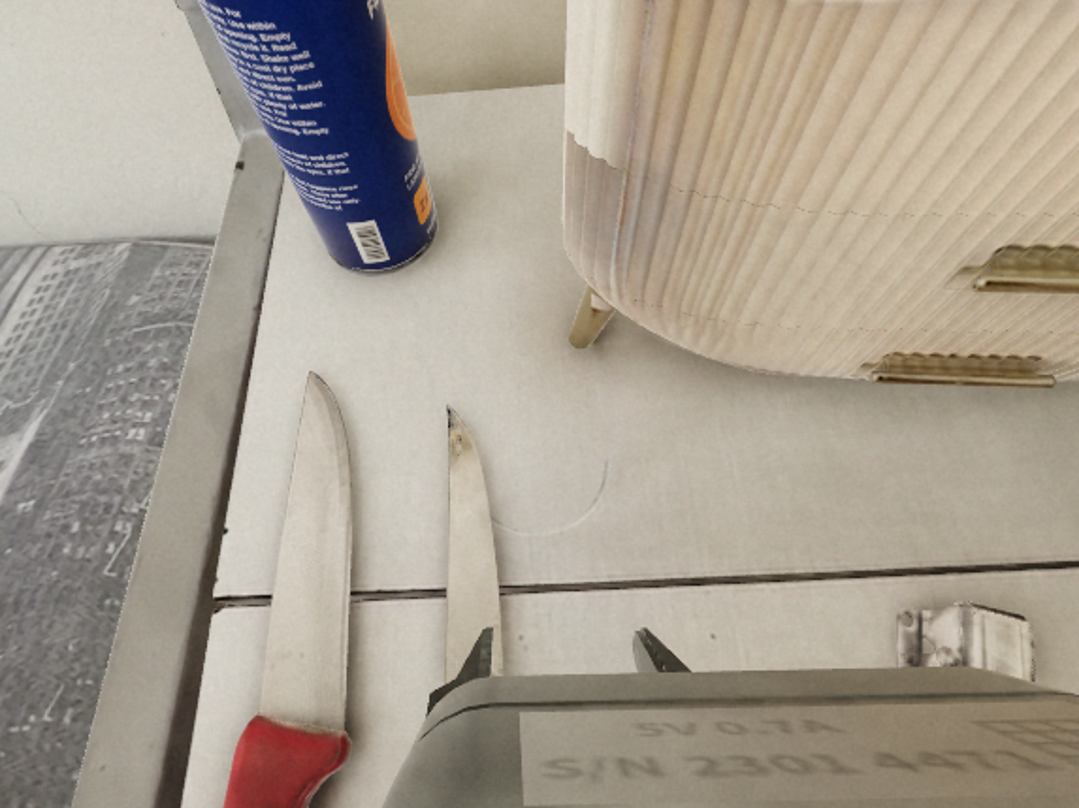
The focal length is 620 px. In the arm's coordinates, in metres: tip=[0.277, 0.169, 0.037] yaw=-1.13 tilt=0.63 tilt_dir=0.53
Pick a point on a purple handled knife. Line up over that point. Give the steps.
Purple handled knife: at (484, 613)
Going straight down, the gripper lands at: (560, 647)
Offset right in the picture ≈ -0.027 m
Offset up in the picture ≈ 0.011 m
Picture right, in the arm's axes = (cos(yaw), sin(yaw)) = (cos(-1.13), sin(-1.13)) = (0.427, -0.904)
Picture up, in the arm's axes = (-sin(yaw), cos(yaw)) = (0.904, 0.427)
Move = offset right · picture right + offset up · picture up = -0.027 · (0.427, -0.904) + 0.011 · (0.904, 0.427) = (-0.002, 0.029) m
Goal = tip + move = (0.277, 0.169) + (-0.002, 0.029) = (0.275, 0.198) m
Length of the move = √((-0.002)² + 0.029²) = 0.029 m
Already lined up (within 0.02 m)? 0.029 ≥ 0.02, so no
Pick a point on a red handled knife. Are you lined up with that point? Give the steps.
Red handled knife: at (309, 571)
Going straight down, the gripper lands at: (560, 647)
Offset right in the picture ≈ -0.094 m
Offset up in the picture ≈ 0.026 m
Picture right, in the arm's axes = (cos(yaw), sin(yaw)) = (cos(-1.13), sin(-1.13)) = (0.427, -0.904)
Picture up, in the arm's axes = (-sin(yaw), cos(yaw)) = (0.904, 0.427)
Move = offset right · picture right + offset up · picture up = -0.094 · (0.427, -0.904) + 0.026 · (0.904, 0.427) = (-0.017, 0.096) m
Goal = tip + move = (0.277, 0.169) + (-0.017, 0.096) = (0.260, 0.265) m
Length of the move = √((-0.017)² + 0.096²) = 0.097 m
Lined up (within 0.02 m)? 0.097 ≥ 0.02, so no
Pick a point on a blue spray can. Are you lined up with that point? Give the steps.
Blue spray can: at (307, 21)
Going straight down, the gripper lands at: (560, 647)
Offset right in the picture ≈ -0.072 m
Offset up in the picture ≈ 0.169 m
Picture right, in the arm's axes = (cos(yaw), sin(yaw)) = (cos(-1.13), sin(-1.13)) = (0.427, -0.904)
Picture up, in the arm's axes = (-sin(yaw), cos(yaw)) = (0.904, 0.427)
Move = offset right · picture right + offset up · picture up = -0.072 · (0.427, -0.904) + 0.169 · (0.904, 0.427) = (0.122, 0.137) m
Goal = tip + move = (0.277, 0.169) + (0.122, 0.137) = (0.399, 0.306) m
Length of the move = √(0.122² + 0.137²) = 0.183 m
Lined up (within 0.02 m)? 0.183 ≥ 0.02, so no
